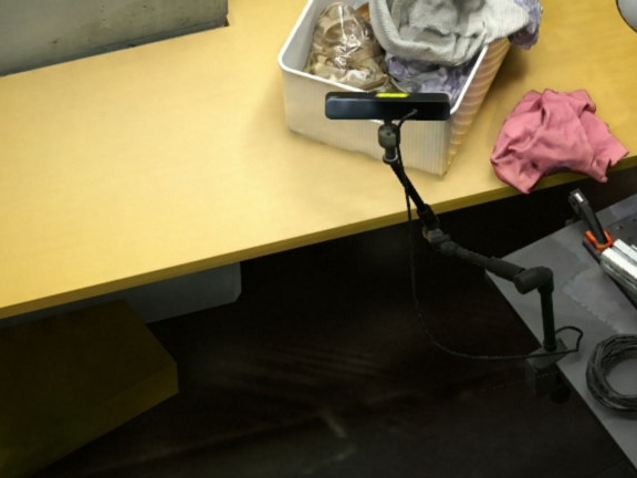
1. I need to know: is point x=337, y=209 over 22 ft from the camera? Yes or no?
No.
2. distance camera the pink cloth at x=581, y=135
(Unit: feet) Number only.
14.6
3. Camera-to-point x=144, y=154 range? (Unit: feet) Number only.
14.8
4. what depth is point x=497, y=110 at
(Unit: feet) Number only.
15.0
